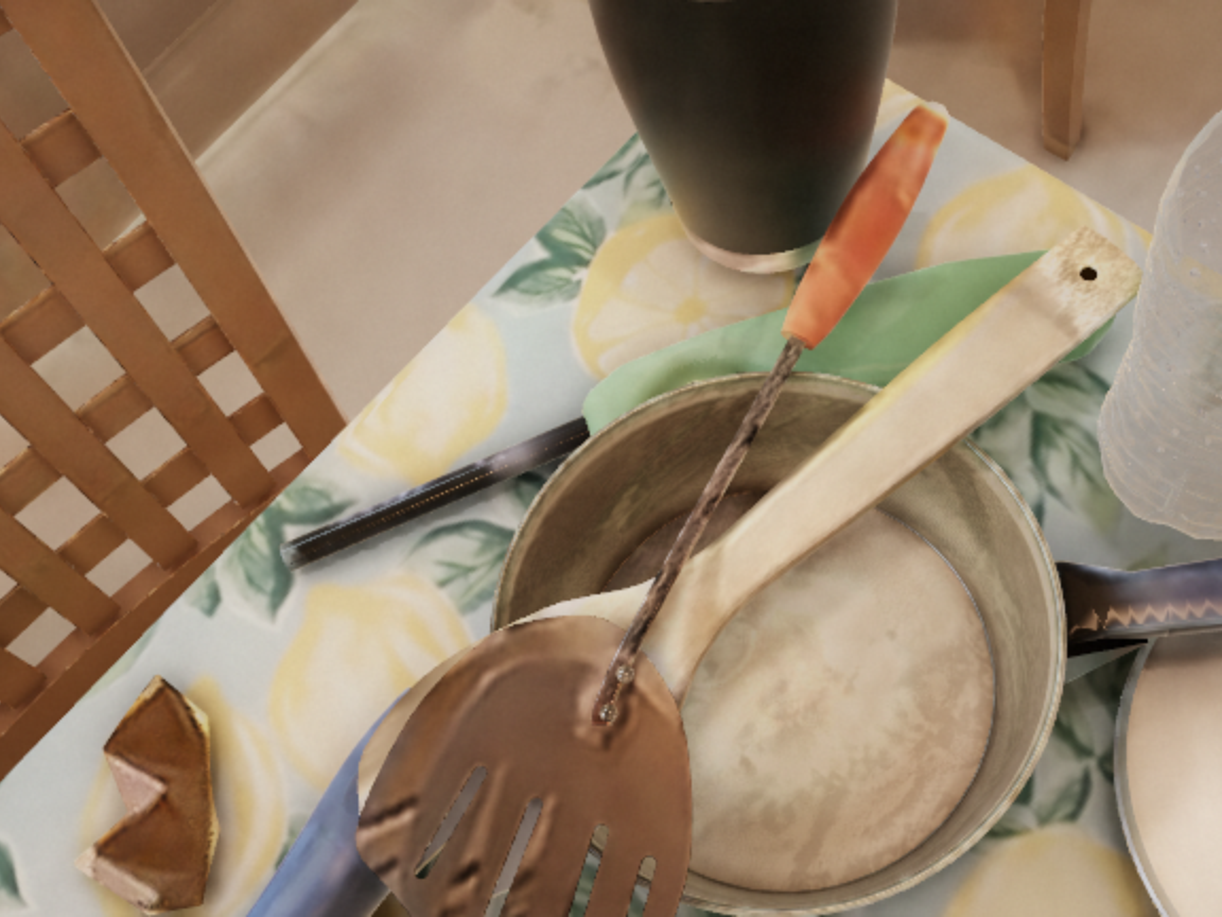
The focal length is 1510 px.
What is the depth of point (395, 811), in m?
0.405
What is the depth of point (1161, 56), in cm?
145.0
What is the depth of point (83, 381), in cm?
150.4
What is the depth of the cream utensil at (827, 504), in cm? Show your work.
True span: about 18.4 cm
Endpoints: (653, 663), (1113, 244)
Span in the image = sqrt((1113 - 653)^2 + (663 - 244)^2) = 622 px
Distance from the camera = focal length * true span / span in the image = 1510 * 18.4 / 622 = 44.7 cm
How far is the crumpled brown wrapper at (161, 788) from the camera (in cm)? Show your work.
True span: about 6.6 cm
Endpoints: (133, 903), (184, 696)
Span in the image = sqrt((184 - 133)^2 + (903 - 696)^2) = 213 px
Distance from the camera = focal length * true span / span in the image = 1510 * 6.6 / 213 = 46.8 cm
